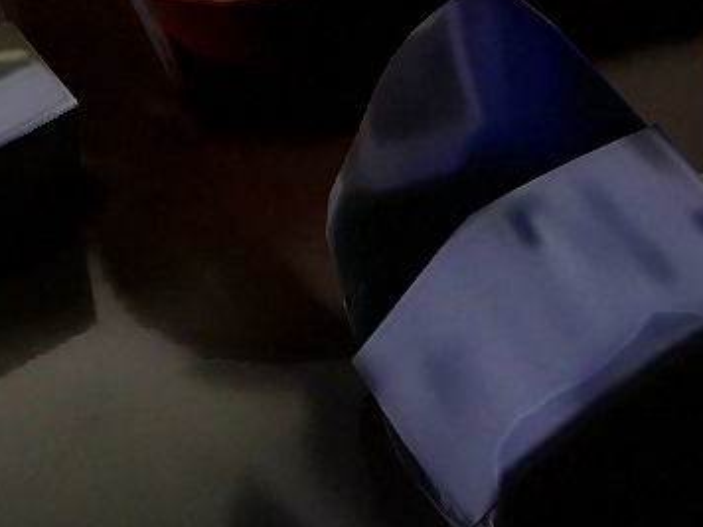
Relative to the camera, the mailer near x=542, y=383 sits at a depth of 4.8 ft.
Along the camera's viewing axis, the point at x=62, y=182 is 5.4 ft out.
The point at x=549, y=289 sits 4.8 ft from the camera.
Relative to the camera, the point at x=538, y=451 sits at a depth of 4.7 ft.
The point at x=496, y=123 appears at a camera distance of 5.0 ft.
